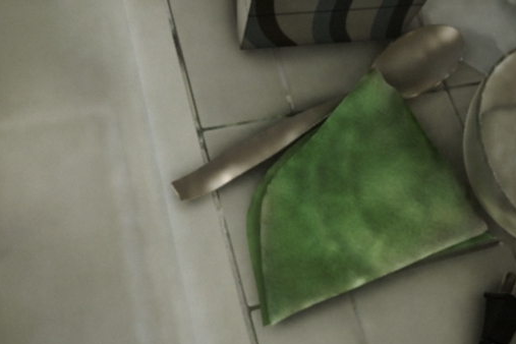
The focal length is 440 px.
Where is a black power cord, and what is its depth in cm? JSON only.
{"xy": [501, 330], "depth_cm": 23.8}
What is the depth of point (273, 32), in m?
0.27
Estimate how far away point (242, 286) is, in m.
0.24
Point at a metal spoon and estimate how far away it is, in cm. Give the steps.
Position in the image: (408, 67)
Edges: (400, 35), (439, 82)
Span in pixels = √((439 − 400)² + (82 − 35)²) = 61 px
Real span ≈ 4.0 cm
Distance = focal length × real span / span in pixels = 440 × 4.0 / 61 = 28.9 cm
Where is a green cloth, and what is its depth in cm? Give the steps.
Position in the image: (309, 234)
Edges: (246, 225), (439, 150)
Span in pixels = √((439 − 246)² + (225 − 150)²) = 207 px
Real span ≈ 11.8 cm
Distance = focal length × real span / span in pixels = 440 × 11.8 / 207 = 25.1 cm
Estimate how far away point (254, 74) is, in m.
0.28
